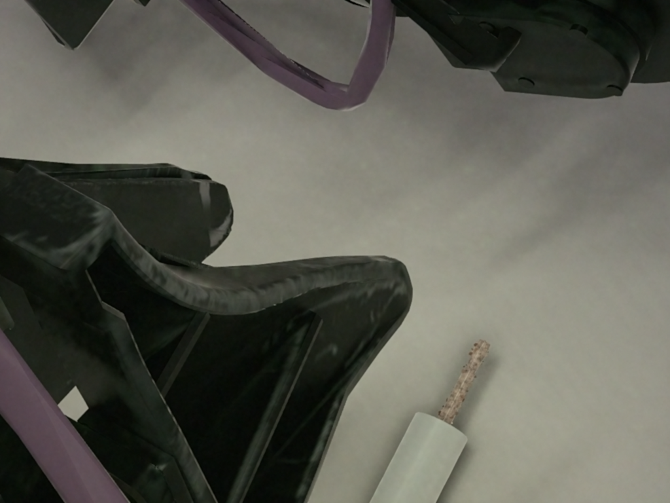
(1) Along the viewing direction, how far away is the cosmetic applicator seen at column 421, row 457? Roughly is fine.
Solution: about 46 centimetres
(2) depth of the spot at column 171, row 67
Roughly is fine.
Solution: about 58 centimetres
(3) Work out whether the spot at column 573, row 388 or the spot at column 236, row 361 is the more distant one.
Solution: the spot at column 573, row 388
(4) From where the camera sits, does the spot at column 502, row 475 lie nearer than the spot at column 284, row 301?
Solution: no
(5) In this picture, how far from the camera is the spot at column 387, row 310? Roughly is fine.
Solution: about 38 centimetres
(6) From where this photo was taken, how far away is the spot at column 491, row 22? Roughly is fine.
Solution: about 39 centimetres
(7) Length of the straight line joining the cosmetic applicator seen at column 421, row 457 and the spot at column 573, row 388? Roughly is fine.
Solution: about 4 centimetres
